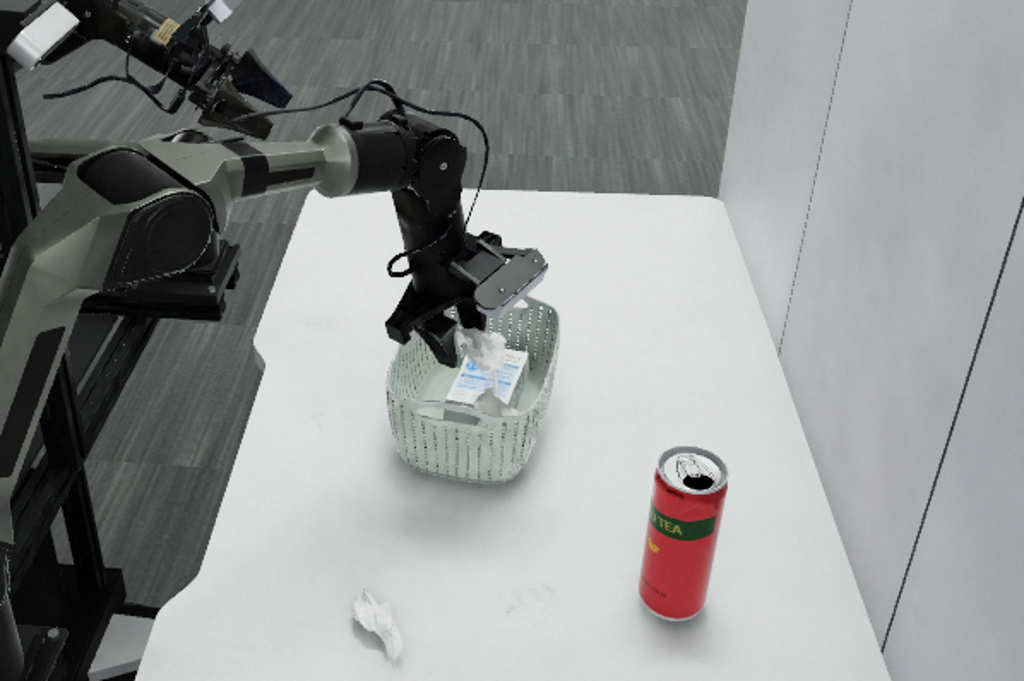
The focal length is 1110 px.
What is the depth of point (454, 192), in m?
0.921
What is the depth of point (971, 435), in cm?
74.8
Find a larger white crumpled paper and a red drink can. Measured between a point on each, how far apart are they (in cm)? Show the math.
Larger white crumpled paper: at (478, 349), depth ≈ 103.6 cm
Red drink can: at (702, 493), depth ≈ 85.3 cm
Gap across the image ≈ 18.3 cm
Depth gap = 103.6 - 85.3 = 18.3 cm
Straight-line distance = sqrt(gap across the image^2 + depth gap^2) = sqrt(18.3^2 + 18.3^2) = 25.9 cm
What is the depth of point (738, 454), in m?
1.107
